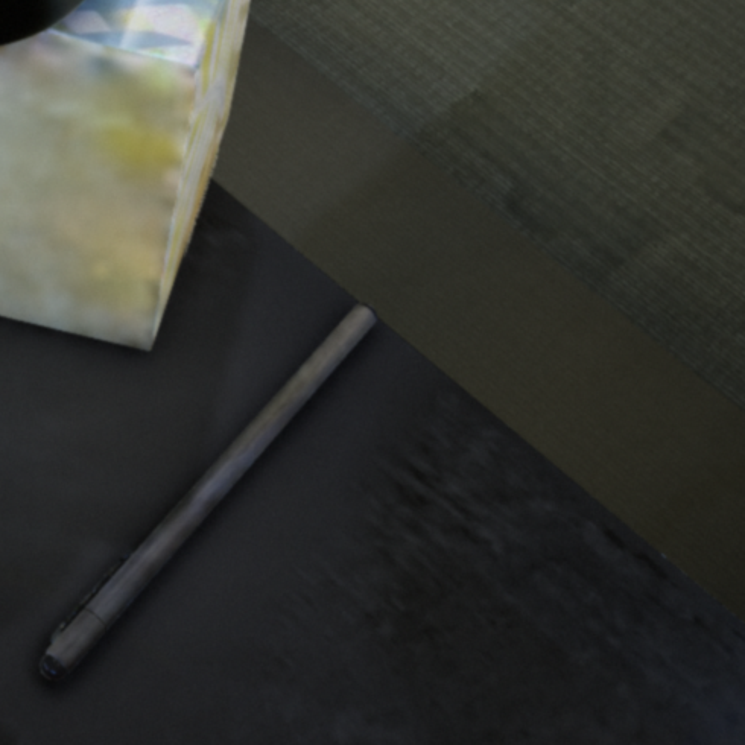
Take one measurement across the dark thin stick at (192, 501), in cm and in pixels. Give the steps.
True size ≈ 15.6 cm
Opposite edges: (42, 674), (365, 304)
Size in pixels = √((365 - 42)² + (674 - 304)²) = 491 px
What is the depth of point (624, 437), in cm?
129.9
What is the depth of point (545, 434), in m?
1.285
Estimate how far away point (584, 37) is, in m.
1.703
